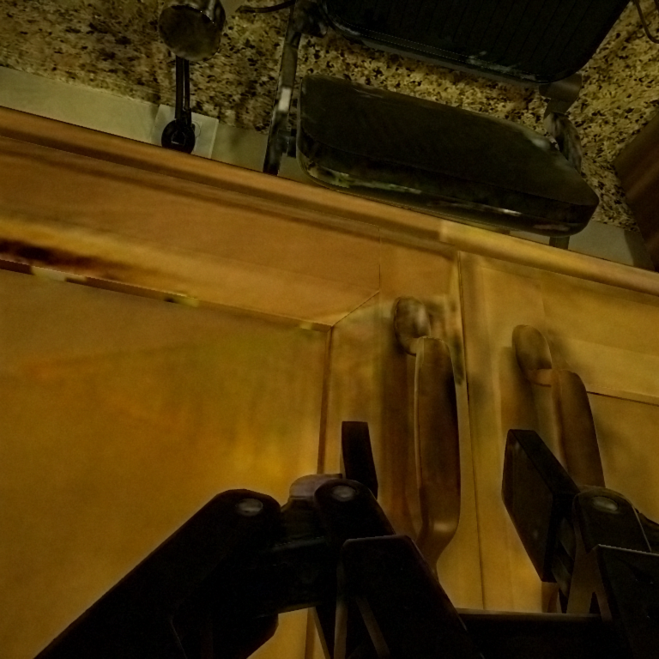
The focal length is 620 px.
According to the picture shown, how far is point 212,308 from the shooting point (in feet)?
0.769

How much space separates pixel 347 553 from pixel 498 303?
0.612 feet

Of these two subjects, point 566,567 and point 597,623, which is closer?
point 597,623

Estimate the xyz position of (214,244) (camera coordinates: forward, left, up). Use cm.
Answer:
(24.0, 4.4, 3.3)

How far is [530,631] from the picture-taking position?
92mm

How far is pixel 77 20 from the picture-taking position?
2.349ft

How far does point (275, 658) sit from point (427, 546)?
0.181 ft

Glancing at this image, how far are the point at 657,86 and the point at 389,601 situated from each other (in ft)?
2.804

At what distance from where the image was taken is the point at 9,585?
17.2 cm

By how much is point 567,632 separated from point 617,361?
0.662 feet

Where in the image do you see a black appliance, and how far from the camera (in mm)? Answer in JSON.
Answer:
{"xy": [426, 172], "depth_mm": 518}

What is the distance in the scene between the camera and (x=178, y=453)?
0.669 ft

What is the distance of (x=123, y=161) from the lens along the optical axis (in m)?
0.270

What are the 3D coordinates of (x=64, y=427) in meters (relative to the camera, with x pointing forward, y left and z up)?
(0.198, 0.085, -0.031)

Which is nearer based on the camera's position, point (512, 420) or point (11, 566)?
point (11, 566)

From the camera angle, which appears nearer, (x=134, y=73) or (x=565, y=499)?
(x=565, y=499)

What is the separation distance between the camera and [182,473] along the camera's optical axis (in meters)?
0.201

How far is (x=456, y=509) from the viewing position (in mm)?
185
